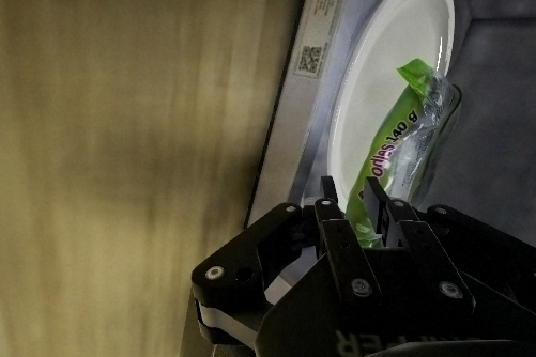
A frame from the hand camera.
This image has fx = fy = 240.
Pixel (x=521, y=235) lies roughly twenty-six centimetres from the fingertips.
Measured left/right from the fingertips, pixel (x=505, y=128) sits twenty-two centimetres right.
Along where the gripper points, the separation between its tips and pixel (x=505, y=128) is fourteen centimetres.
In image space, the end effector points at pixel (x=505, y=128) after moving up.
